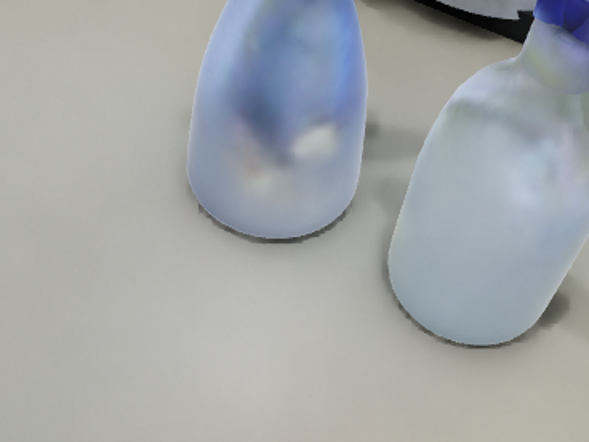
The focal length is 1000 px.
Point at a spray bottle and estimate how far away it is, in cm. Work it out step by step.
Location: (500, 162)
Edge pixels: (414, 166), (587, 237)
Size in pixels = √((587 − 414)² + (237 − 166)²) = 187 px
Actual size ≈ 6.5 cm
Depth = focal length × actual size / size in pixels = 1000 × 6.5 / 187 = 34.8 cm
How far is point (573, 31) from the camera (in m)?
0.302
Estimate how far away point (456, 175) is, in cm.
34.0
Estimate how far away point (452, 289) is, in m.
0.372
